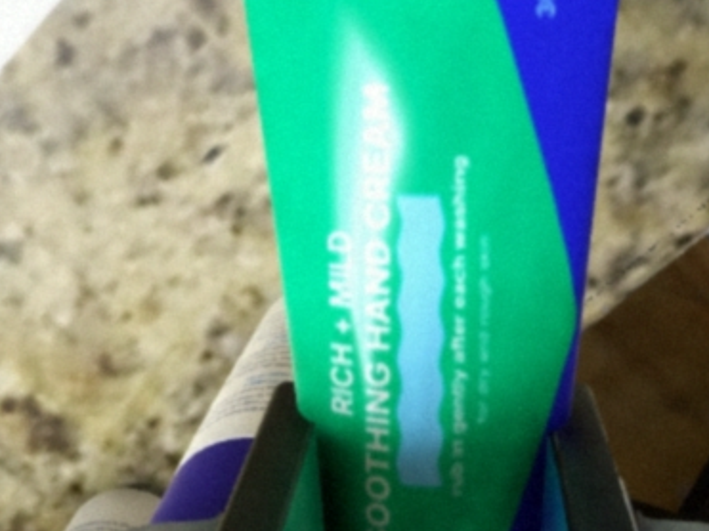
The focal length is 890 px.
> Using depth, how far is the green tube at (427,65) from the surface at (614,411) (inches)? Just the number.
46
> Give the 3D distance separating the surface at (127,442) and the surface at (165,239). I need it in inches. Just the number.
3
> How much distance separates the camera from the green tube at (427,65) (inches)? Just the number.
4
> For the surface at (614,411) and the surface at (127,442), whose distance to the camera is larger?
surface at (614,411)
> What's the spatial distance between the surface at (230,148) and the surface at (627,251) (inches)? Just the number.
4
